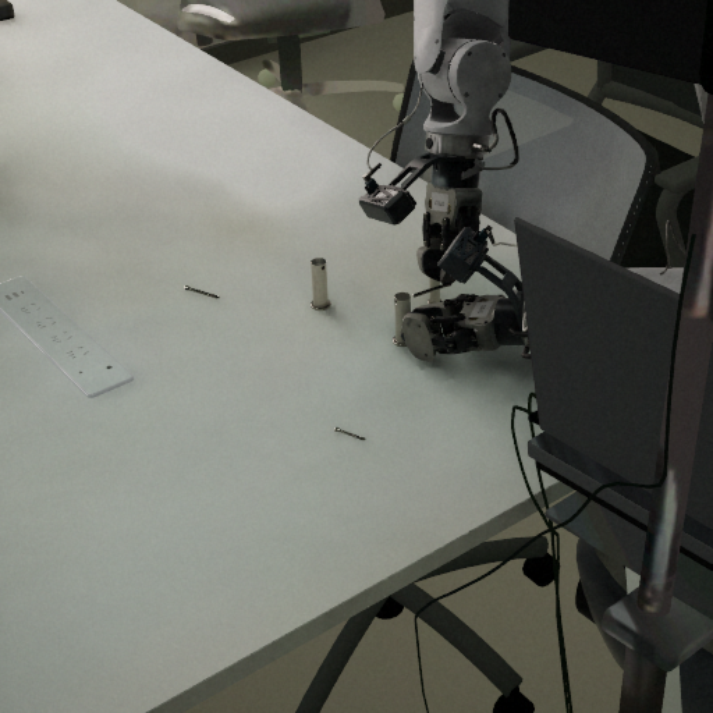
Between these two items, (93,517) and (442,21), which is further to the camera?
(442,21)

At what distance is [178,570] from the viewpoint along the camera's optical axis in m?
1.50

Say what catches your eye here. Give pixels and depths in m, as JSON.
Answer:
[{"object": "silver metal pin", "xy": [322, 300], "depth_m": 1.874}]

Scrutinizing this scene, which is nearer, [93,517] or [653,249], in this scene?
[93,517]

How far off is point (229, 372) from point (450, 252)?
0.31 metres

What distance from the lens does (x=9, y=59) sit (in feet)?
8.40

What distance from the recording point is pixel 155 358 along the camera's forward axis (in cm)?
180.6

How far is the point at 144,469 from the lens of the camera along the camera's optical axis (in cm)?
163.2

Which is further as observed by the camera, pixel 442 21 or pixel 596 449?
pixel 442 21

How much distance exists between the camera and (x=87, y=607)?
4.789 ft

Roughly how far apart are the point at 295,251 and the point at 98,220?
0.30 meters

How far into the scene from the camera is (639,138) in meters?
1.90

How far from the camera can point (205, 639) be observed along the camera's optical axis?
1.42 meters

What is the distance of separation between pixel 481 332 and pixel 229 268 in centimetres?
41.1

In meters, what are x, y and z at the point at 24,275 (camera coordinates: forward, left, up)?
(1.976, 0.439, 0.108)

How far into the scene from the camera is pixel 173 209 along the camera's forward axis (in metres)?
2.11

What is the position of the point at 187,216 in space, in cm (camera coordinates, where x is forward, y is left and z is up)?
(209.0, 23.7, 19.6)

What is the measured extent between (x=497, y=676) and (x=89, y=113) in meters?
1.08
